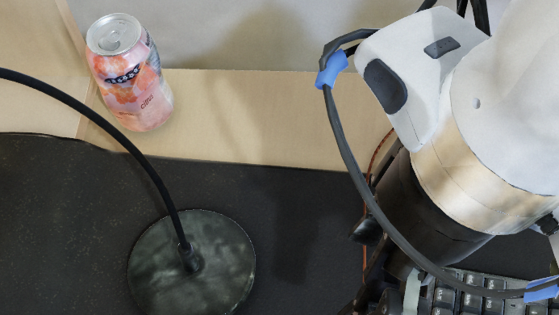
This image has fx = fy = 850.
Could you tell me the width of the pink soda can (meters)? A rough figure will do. roughly 0.07 m
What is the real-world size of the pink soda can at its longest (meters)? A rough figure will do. roughly 0.12 m
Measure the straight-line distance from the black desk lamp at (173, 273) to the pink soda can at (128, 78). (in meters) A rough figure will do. roughly 0.19 m
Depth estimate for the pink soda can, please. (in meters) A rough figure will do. roughly 0.81 m
